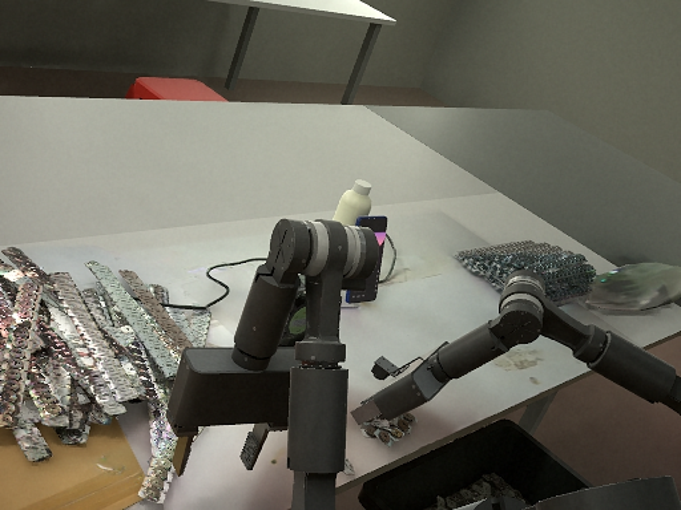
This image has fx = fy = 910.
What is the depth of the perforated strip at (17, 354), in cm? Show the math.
Actual size ≈ 3.2 cm
Opposite edges: (4, 352), (30, 357)
Size in the image = √((30 - 4)² + (357 - 352)²) = 26 px
Distance from the camera = focal length · actual size / size in the image = 910 · 3.2 / 26 = 112.0 cm
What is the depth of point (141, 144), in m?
1.975
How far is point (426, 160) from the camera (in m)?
2.589
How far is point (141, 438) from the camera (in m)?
1.154
